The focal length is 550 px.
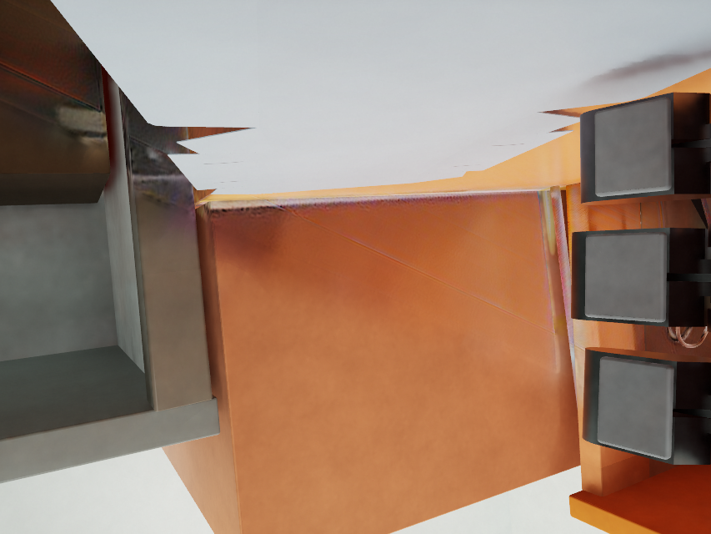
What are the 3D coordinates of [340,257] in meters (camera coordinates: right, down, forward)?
(-0.013, -0.008, 0.461)

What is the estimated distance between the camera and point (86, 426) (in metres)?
0.375

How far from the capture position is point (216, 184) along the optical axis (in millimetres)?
322

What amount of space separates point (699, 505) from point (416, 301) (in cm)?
30.2

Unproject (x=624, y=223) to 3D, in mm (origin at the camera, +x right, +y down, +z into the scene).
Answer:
(263, -43, 546)

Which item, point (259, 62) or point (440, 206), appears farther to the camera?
point (440, 206)

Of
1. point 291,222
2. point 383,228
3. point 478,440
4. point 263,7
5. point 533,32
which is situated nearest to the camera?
point 263,7

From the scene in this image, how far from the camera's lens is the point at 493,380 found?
53.5 cm

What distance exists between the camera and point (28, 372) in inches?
24.37

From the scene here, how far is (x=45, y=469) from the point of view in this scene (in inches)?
14.27

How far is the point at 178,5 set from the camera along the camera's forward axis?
0.339 feet

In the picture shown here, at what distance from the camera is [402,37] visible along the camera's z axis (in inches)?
5.12

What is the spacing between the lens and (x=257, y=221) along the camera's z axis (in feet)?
1.403

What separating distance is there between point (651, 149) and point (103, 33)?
0.145 m

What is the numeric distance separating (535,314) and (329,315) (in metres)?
0.231

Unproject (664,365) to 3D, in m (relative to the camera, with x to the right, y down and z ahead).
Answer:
(0.086, 0.028, 0.157)

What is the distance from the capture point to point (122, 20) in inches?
4.22

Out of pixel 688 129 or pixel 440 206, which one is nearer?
pixel 688 129

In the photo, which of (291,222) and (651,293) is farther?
(291,222)

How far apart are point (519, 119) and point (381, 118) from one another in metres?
0.063

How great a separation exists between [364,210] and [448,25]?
0.348 meters

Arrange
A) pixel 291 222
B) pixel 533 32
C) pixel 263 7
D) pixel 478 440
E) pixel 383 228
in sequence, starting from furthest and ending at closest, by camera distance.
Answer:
pixel 478 440 > pixel 383 228 > pixel 291 222 > pixel 533 32 > pixel 263 7

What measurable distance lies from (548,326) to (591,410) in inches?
16.44
